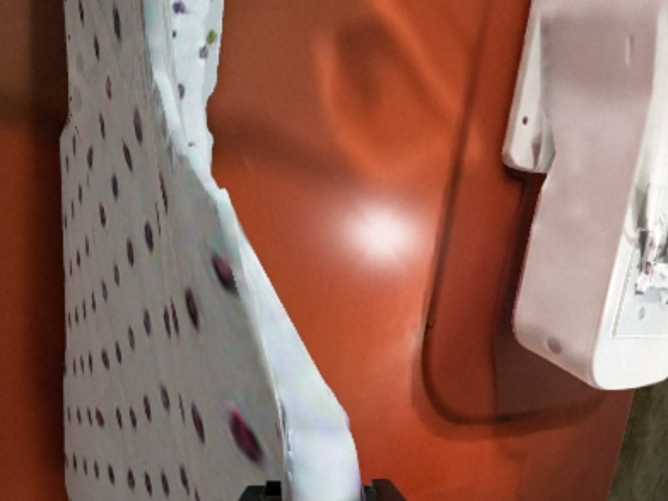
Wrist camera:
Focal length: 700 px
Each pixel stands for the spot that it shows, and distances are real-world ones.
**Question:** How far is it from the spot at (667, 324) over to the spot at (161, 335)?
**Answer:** They're about 43 centimeters apart.

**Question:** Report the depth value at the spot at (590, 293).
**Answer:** Close to 45 centimeters.

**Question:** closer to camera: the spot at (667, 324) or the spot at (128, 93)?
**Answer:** Looks like the spot at (128, 93).

